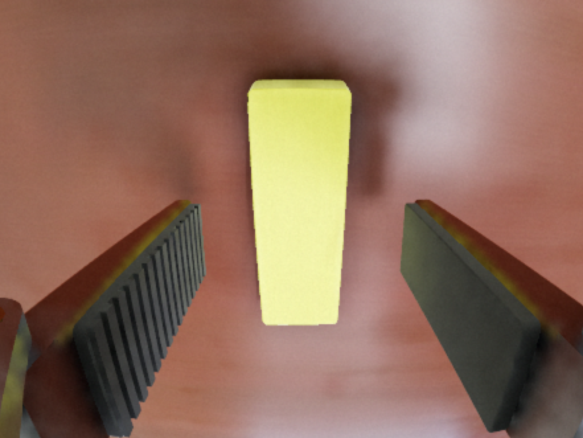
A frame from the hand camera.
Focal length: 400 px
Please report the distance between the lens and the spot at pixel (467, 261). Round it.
Roughly 6 cm
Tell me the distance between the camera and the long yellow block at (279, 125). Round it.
Roughly 11 cm
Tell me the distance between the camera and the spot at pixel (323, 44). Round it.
Roughly 11 cm
